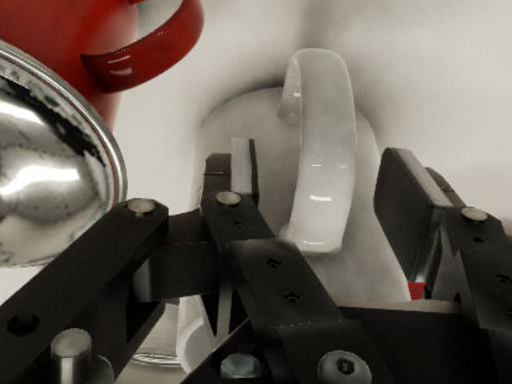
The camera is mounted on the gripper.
How much should the claw move across and up or down to aim at the surface at (x=497, y=20) (millimetres)? Format: JSON Use signs: + is right and up.
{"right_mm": 73, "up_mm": 35}
